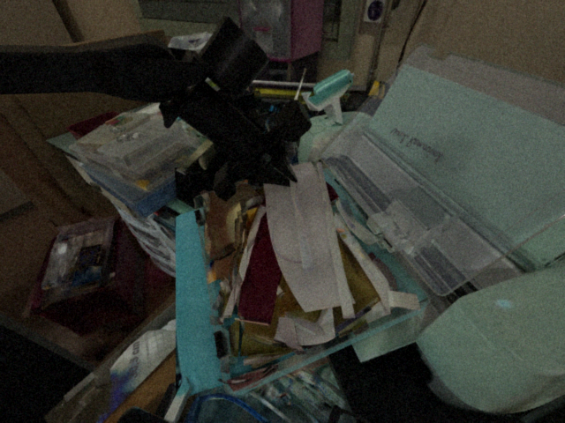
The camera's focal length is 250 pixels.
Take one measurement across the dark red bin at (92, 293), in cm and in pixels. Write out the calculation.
True size ≈ 45.7 cm
Opposite edges: (68, 235), (96, 338)
Size in pixels = √((96 - 68)² + (338 - 235)²) = 107 px
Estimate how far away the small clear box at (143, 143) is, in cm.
53.8
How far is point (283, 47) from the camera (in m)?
0.677
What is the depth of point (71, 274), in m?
0.925
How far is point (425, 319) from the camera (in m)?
0.343
